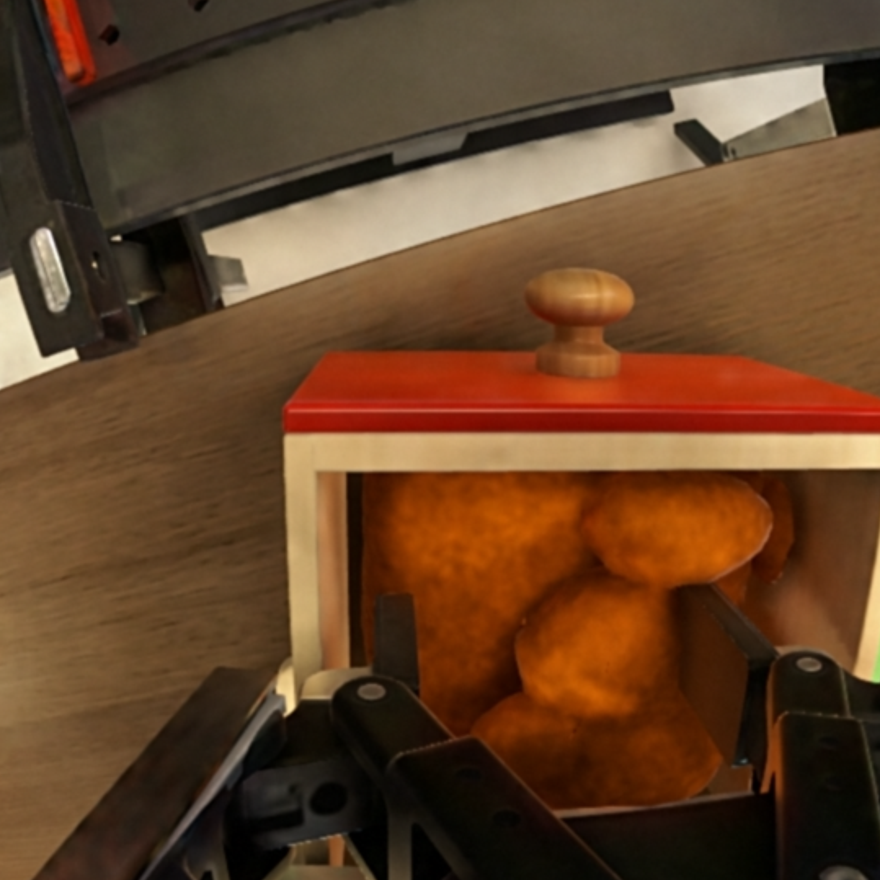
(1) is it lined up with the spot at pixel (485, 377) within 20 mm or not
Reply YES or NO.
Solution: NO
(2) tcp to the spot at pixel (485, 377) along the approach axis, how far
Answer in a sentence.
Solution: The along-axis distance from the fingertips to the spot at pixel (485, 377) works out to 0.009 m.
